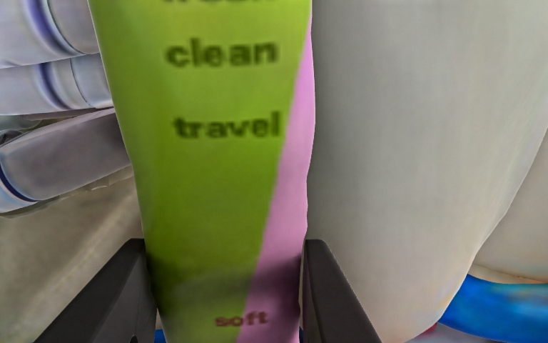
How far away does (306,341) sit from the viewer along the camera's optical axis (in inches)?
3.33

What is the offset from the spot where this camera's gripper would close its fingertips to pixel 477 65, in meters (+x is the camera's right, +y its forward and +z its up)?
(0.044, 0.004, 0.034)

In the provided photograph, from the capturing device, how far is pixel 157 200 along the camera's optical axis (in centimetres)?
7.5

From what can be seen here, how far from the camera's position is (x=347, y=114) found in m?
0.089

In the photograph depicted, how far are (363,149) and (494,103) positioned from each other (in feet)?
0.118

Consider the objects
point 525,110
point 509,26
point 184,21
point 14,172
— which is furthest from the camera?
point 14,172

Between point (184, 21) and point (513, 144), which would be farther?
point (513, 144)

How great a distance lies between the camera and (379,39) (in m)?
0.080

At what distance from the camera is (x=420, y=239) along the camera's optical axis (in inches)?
4.79

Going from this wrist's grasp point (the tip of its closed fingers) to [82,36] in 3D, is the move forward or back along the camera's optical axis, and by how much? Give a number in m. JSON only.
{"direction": "forward", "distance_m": 0.048}

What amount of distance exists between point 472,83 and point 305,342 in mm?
54

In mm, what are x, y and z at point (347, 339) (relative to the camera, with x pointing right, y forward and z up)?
(8, 64, -19)

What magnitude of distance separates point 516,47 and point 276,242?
6.5 centimetres

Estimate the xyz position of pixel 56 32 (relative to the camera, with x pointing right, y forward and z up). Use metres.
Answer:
(-0.055, 0.141, 0.035)

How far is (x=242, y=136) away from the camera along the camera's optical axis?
0.067 metres

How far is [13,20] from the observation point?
14.0cm

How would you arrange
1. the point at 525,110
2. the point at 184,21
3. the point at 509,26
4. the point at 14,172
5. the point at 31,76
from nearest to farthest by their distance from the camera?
the point at 184,21 < the point at 509,26 < the point at 525,110 < the point at 31,76 < the point at 14,172

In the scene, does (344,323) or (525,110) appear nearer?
(344,323)

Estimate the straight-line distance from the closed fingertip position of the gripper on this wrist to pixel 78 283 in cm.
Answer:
18.6

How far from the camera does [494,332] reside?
0.177m

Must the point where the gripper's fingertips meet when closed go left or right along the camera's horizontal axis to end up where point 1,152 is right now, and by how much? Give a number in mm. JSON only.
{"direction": "left", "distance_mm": 88}

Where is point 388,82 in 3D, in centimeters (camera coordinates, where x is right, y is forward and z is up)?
(1.8, 8.6, 1.4)

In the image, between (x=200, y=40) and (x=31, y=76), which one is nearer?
(x=200, y=40)

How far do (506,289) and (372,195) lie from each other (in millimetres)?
109

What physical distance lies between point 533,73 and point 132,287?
0.099 m

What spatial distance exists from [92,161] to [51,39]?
0.205 feet

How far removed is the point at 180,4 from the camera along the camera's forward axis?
5.6 centimetres
